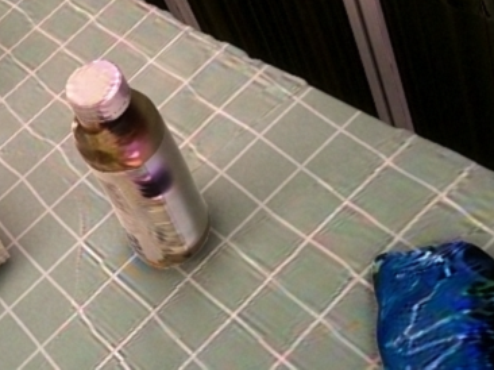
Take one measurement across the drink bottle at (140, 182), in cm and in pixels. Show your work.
Physical size ≈ 5.9 cm
Endpoints: (109, 199), (184, 158)
Size in pixels = √((184 - 109)² + (199 - 158)²) = 85 px
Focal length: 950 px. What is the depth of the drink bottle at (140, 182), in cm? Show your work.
Distance from the camera = focal length × physical size / size in pixels = 950 × 5.9 / 85 = 65.9 cm
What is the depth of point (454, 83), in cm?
95.2
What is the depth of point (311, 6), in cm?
107.1
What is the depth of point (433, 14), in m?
0.883
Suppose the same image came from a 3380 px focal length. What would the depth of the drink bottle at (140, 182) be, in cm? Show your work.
Distance from the camera = focal length × physical size / size in pixels = 3380 × 5.9 / 85 = 234.6 cm
